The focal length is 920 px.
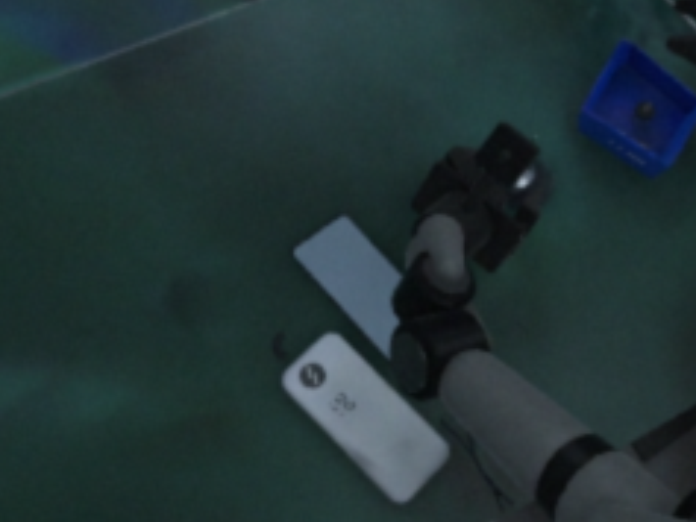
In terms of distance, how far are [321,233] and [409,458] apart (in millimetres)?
233

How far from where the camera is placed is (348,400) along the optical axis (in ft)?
2.787

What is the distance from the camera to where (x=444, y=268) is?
0.726 metres

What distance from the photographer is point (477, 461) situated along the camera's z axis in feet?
2.761

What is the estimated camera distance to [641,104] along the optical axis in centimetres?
94.0

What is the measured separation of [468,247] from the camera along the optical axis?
2.578 feet

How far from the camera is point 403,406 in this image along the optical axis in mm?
849

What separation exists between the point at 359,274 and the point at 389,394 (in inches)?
4.76

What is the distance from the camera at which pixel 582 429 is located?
610 millimetres

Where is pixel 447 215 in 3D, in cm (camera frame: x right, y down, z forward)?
(8.7, -3.9, 78.4)

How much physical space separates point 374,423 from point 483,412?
216 millimetres

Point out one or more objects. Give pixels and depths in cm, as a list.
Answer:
- white power bank (392,432): 84.1 cm
- phone (359,300): 88.6 cm
- blue parts bin (682,112): 96.5 cm

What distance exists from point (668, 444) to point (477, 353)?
0.854 m

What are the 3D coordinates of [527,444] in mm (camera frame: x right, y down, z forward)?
(120, 122, 608)

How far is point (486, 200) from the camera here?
2.640 ft
